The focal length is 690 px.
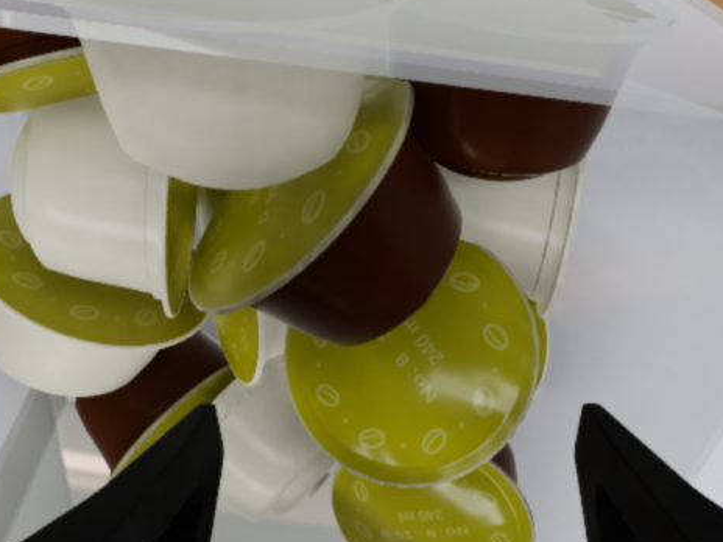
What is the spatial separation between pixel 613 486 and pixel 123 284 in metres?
0.10

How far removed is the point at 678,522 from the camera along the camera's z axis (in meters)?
0.09

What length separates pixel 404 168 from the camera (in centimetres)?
11.4

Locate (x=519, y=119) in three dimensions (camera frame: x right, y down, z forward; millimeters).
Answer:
(26, -25, 110)

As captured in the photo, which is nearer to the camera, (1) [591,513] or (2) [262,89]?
(2) [262,89]

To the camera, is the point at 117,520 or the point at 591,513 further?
the point at 591,513

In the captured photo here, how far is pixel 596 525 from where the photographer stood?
0.12 meters

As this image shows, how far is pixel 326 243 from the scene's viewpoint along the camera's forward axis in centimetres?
10.3

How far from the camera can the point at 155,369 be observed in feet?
0.61

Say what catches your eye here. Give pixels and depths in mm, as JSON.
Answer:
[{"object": "brown pod", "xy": [379, 249], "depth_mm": 113}]

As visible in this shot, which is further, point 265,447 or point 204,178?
point 265,447

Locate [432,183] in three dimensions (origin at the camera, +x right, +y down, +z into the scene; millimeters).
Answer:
(13, -16, 121)

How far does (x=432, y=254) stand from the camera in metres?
0.12

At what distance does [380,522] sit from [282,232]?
10.8 centimetres

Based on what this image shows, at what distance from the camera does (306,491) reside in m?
0.19

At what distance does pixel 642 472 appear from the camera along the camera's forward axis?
0.10 meters

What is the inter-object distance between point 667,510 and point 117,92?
96mm

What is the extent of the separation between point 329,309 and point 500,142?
0.04 meters
